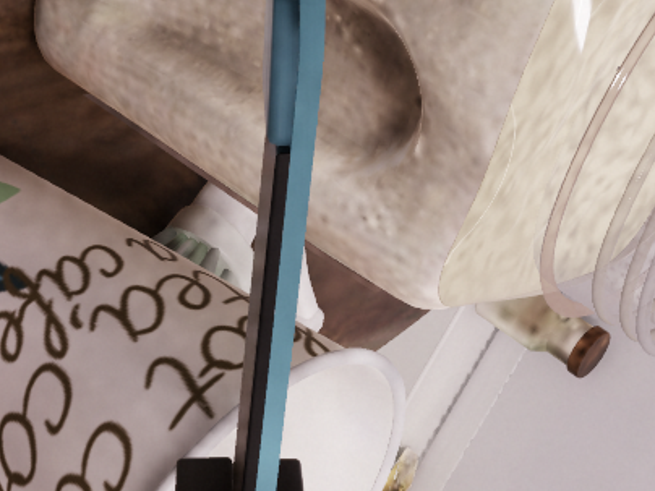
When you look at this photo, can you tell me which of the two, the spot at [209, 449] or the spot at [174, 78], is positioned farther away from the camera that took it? the spot at [174, 78]
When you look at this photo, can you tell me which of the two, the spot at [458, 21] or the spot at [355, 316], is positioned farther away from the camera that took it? the spot at [355, 316]
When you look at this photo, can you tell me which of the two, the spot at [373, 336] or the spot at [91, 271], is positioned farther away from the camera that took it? the spot at [373, 336]
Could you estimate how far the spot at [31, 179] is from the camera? 11.4 inches
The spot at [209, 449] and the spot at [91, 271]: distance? 2.1 inches
